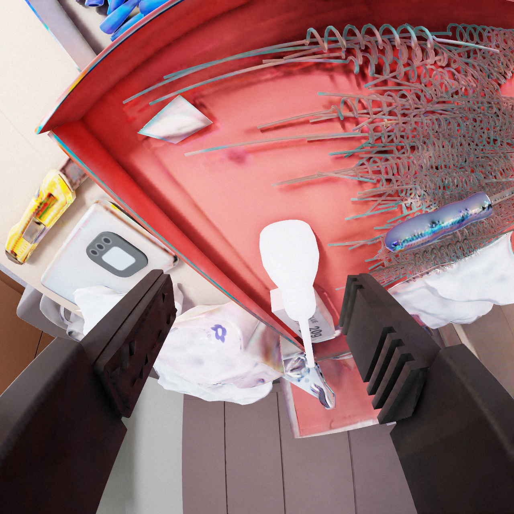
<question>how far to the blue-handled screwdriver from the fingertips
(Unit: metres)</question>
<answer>0.135 meters</answer>
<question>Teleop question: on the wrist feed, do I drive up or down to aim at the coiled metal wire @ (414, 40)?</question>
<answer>Up</answer>
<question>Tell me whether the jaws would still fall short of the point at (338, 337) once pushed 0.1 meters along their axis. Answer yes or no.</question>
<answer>Yes</answer>
